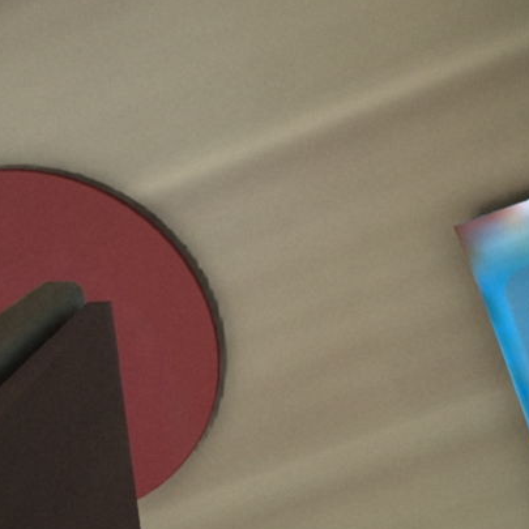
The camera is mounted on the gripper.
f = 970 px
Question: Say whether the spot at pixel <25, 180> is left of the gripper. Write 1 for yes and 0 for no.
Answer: 1

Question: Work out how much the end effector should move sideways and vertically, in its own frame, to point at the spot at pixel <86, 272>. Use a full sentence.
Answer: The gripper should go 80 mm to the left and 29 mm down.

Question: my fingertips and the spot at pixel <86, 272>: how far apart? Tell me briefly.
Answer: About 165 mm straight-line.

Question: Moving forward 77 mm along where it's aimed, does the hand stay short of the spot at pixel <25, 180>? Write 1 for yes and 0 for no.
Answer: 1

